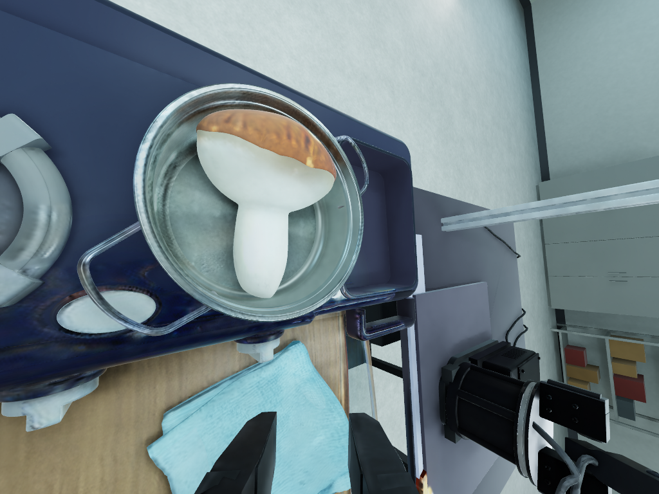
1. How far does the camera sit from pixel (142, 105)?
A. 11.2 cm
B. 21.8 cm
A. 11.2 cm
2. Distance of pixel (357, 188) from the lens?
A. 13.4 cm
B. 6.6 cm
A. 13.4 cm
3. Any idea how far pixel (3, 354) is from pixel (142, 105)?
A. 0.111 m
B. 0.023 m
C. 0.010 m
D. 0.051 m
A. 0.111 m
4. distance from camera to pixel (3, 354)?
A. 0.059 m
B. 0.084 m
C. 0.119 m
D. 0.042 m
B. 0.084 m
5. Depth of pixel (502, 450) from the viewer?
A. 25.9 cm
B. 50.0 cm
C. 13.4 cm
A. 25.9 cm
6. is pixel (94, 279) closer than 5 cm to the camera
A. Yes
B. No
B. No
